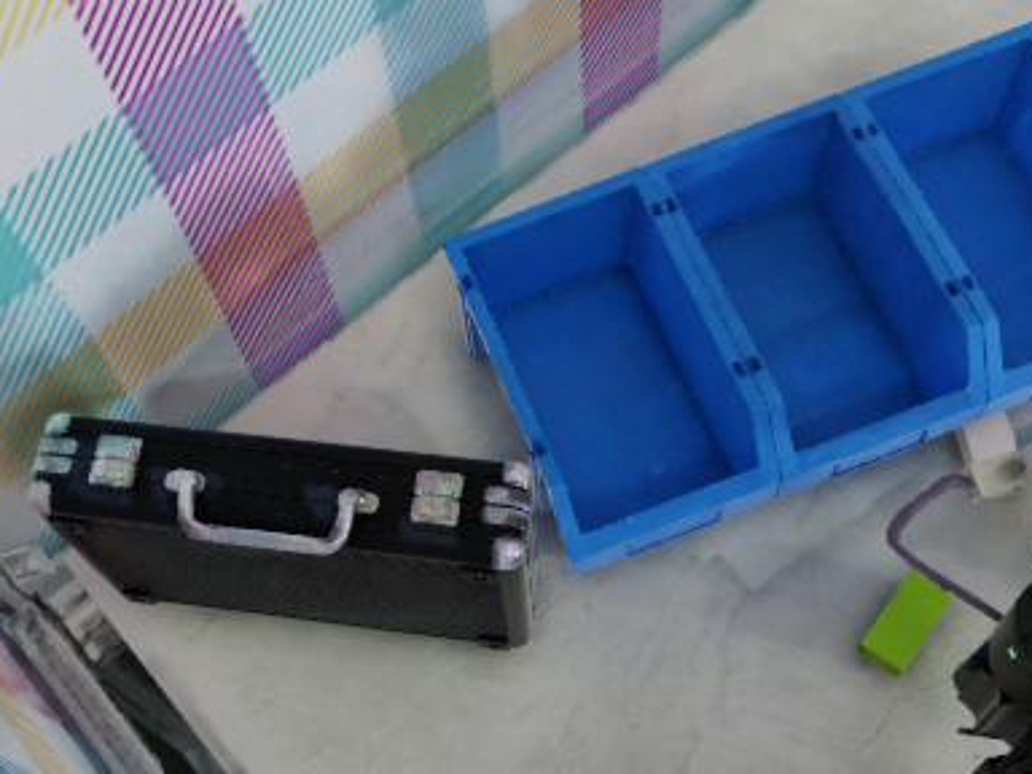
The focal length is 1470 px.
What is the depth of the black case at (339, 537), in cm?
87.7
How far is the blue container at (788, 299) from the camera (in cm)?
102.7
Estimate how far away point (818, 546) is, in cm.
102.7
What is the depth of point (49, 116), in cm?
79.7
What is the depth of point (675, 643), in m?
1.01
